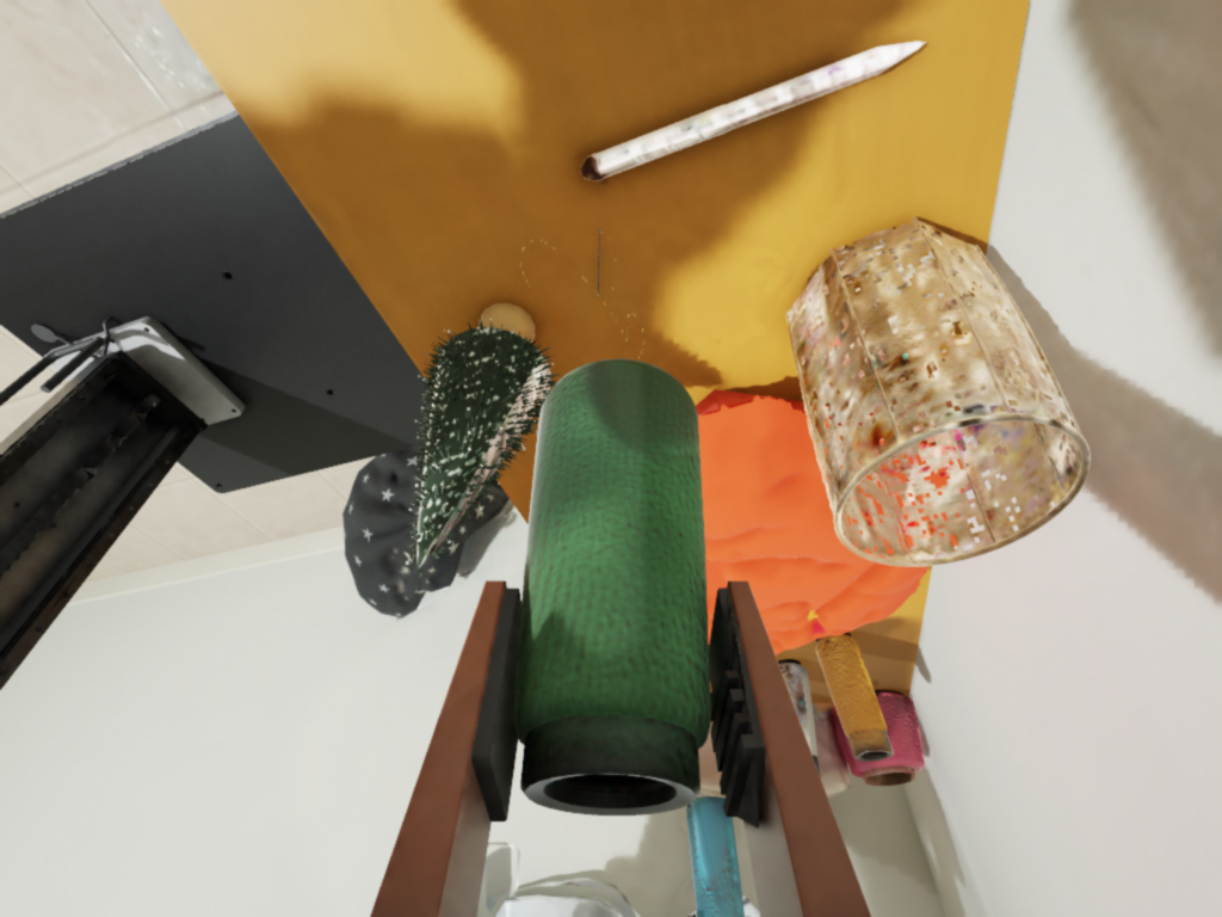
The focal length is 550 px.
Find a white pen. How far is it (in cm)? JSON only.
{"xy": [843, 73], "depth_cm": 20.5}
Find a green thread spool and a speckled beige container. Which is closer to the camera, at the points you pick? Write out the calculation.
Green thread spool: pixel (600, 530), depth: about 11.2 cm
Speckled beige container: pixel (890, 302), depth: about 21.9 cm
Comparison: 11.2 < 21.9
Closer: green thread spool
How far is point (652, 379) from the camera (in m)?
0.14
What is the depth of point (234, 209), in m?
0.62
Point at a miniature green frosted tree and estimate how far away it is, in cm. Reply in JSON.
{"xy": [500, 369], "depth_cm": 23.4}
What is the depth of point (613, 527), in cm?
11.3
